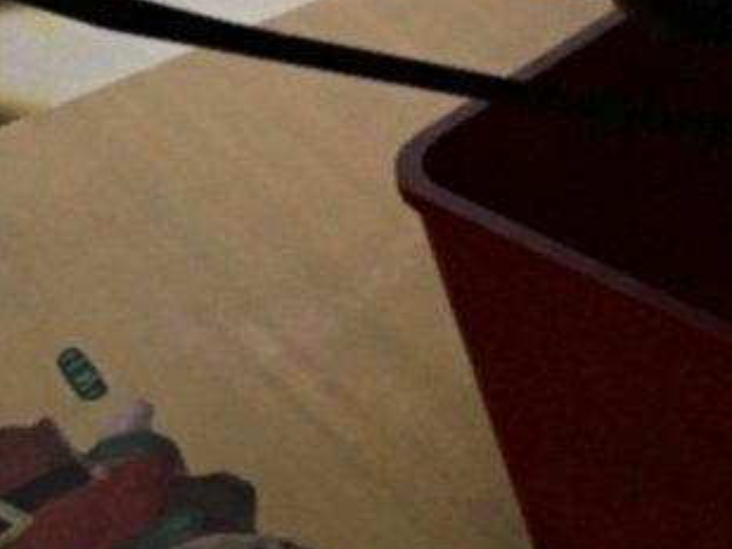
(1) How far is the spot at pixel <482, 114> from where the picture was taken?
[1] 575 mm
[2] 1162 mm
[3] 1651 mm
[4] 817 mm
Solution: [1] 575 mm
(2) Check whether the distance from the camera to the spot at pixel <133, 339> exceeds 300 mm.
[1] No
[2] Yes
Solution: [2] Yes
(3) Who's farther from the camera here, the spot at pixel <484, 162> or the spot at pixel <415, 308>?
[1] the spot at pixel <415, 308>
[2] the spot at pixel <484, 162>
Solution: [1] the spot at pixel <415, 308>
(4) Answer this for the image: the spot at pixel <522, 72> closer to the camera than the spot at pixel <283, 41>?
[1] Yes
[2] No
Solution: [2] No
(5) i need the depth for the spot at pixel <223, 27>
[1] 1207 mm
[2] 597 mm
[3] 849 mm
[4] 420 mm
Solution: [4] 420 mm
